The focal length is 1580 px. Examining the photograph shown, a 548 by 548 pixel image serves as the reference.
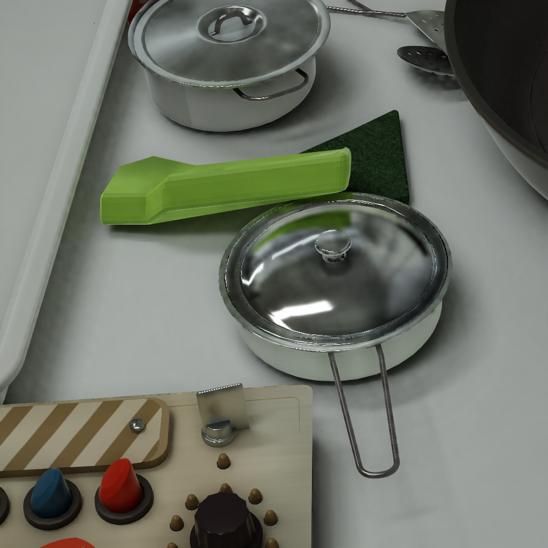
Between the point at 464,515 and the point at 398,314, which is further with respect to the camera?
the point at 398,314

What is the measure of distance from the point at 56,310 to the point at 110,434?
120 millimetres

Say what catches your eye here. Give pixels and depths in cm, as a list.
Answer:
- bright green block (162, 196): 72.7 cm
- small steel pan (327, 366): 65.7 cm
- round metal cookware (340, 275): 66.7 cm
- metal spatula (435, 24): 83.9 cm
- black skimmer (448, 68): 82.0 cm

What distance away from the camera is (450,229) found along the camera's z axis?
0.733m

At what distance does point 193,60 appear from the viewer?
77.8 cm

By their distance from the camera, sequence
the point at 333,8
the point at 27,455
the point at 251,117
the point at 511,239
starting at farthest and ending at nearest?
the point at 333,8, the point at 251,117, the point at 511,239, the point at 27,455

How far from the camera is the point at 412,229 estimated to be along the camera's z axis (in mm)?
694

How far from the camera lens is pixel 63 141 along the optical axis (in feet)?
2.495

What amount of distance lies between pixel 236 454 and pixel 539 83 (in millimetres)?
293

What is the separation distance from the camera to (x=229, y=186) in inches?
28.20

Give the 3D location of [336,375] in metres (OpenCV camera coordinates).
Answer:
(0.025, 0.040, 0.629)

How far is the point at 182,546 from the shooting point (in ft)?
1.894

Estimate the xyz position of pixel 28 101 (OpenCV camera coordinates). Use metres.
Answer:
(-0.129, -0.091, 0.832)

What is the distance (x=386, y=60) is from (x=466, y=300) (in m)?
0.188

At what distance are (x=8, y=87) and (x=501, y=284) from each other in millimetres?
298

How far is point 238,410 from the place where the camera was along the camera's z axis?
607 mm

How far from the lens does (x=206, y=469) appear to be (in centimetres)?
60.3

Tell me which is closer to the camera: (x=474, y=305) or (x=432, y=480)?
(x=432, y=480)
